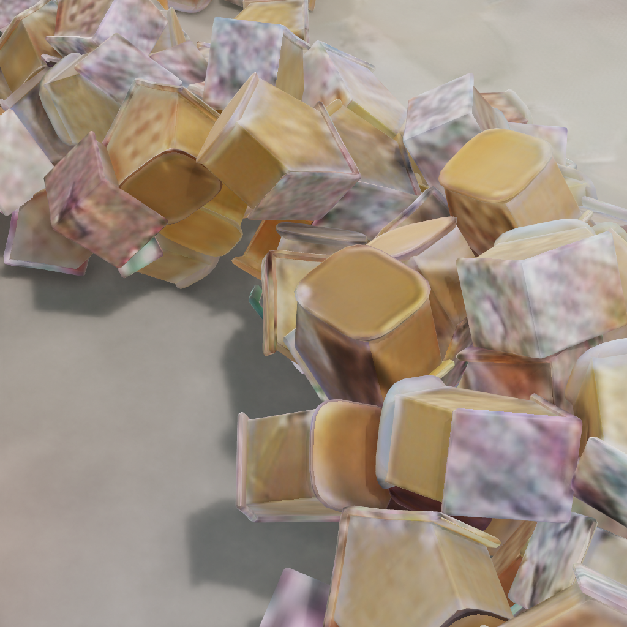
Compared with the spot at (431,600), is the spot at (71,147) closer to the camera? Yes or no? No
camera-to-spot at (544,169) minus camera-to-spot at (303,425) (mm)? 87
Which one is more distant from the lens: the spot at (346,229) or the spot at (607,426)? spot at (346,229)
does the spot at (618,344) sit further than 250 millimetres away from the lens
Yes or no? Yes
Give me the direct distance from the spot at (303,425) to the spot at (618,344). (Unit: mm) 138
